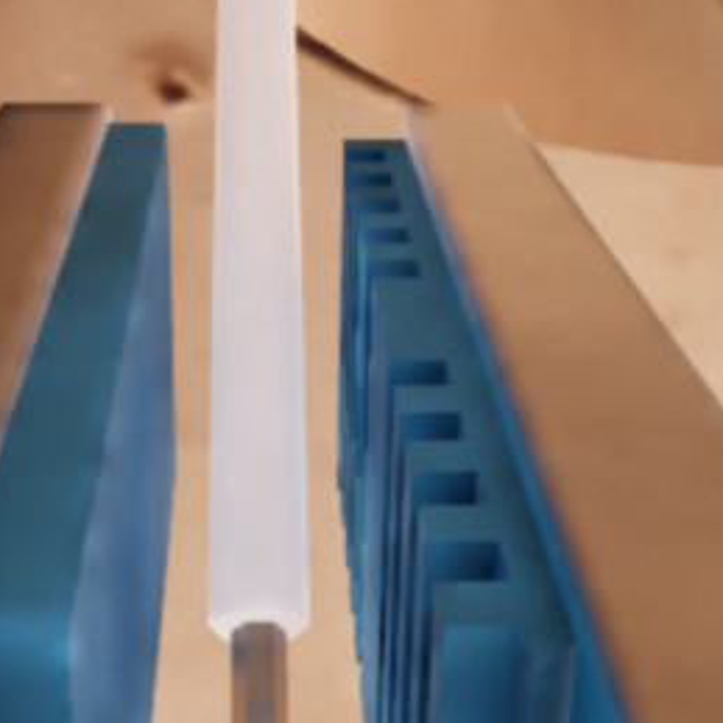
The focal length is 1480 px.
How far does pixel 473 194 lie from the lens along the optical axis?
65 mm

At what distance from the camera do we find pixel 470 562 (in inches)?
1.64

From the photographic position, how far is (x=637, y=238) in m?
0.12

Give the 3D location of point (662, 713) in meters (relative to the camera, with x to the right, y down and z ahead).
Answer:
(0.007, 0.008, 0.032)

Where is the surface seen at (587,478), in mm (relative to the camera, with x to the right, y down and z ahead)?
(6, 3, 42)

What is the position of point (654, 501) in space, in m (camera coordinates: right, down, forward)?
(0.008, 0.004, 0.041)

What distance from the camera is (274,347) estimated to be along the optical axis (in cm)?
7.6

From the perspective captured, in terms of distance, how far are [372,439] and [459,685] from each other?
0.072 feet

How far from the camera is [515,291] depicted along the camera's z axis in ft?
0.18

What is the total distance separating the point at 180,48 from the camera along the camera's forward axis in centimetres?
12.7

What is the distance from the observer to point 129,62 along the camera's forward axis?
12.6cm

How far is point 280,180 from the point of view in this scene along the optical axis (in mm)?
82

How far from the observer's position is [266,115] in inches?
3.30
